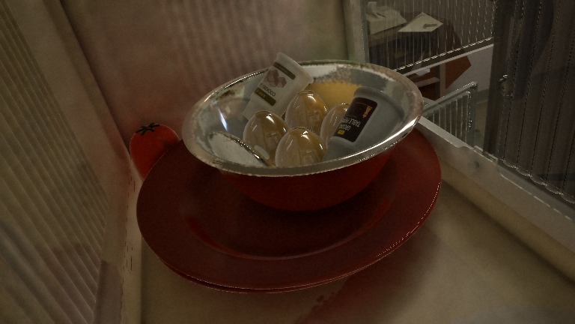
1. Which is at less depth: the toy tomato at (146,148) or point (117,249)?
point (117,249)
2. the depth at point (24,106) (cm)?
22.6 centimeters
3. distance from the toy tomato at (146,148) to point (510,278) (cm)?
33.0 centimeters
